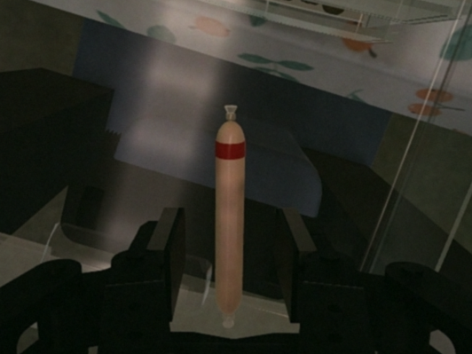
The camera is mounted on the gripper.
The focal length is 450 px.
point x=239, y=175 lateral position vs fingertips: Right by 0.4 centimeters.
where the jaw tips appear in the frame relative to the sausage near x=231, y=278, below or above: Above.
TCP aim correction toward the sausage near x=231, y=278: Right by 0.1 centimeters / down by 2.3 centimeters.
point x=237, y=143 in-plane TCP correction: Right by 0.2 centimeters / up by 3.1 centimeters.
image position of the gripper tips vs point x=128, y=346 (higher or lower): Higher.
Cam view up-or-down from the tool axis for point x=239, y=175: Up.
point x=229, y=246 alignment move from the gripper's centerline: Left by 0.0 centimeters / down by 0.9 centimeters.
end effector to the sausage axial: 1.6 centimeters.
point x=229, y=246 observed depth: 17.1 centimeters.
